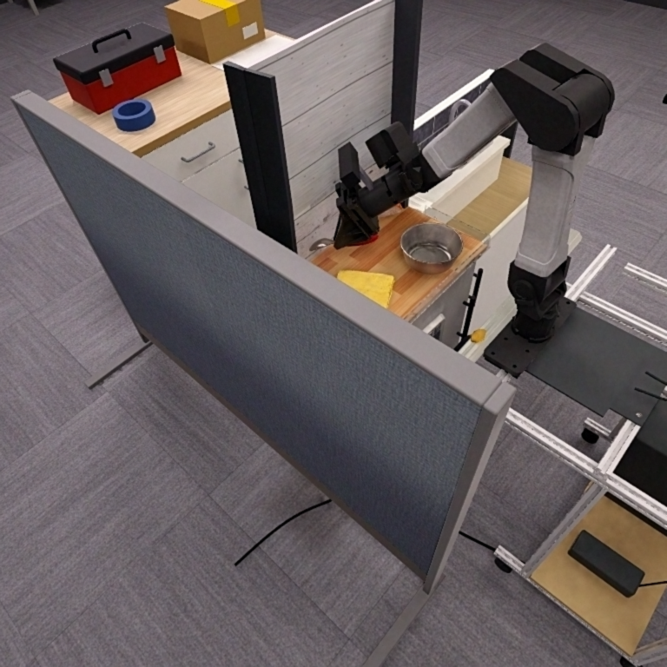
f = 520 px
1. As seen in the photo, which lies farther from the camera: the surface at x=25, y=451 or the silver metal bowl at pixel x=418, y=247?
surface at x=25, y=451
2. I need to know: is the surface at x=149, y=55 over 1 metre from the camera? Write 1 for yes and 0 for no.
1
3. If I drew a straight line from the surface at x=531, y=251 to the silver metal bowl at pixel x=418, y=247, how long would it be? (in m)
0.33
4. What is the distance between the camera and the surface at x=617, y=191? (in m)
2.09
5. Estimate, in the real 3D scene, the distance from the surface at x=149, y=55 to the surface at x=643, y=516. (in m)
1.76
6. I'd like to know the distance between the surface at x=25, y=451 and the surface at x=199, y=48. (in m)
1.33
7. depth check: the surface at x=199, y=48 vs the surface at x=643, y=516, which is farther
surface at x=199, y=48
